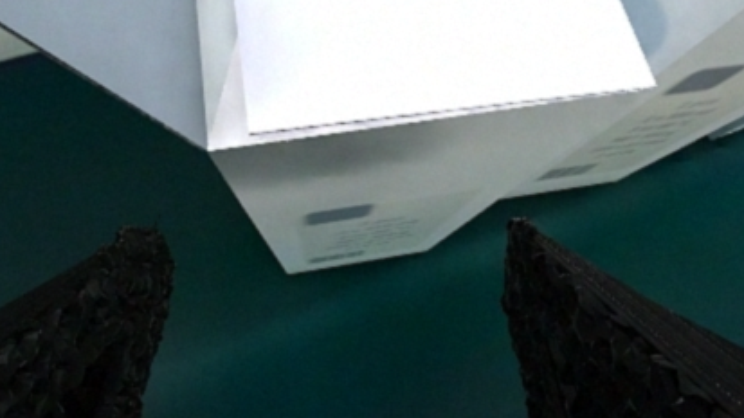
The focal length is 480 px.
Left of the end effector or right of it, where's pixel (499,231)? right
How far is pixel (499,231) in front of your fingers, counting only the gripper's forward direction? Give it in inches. 6.2
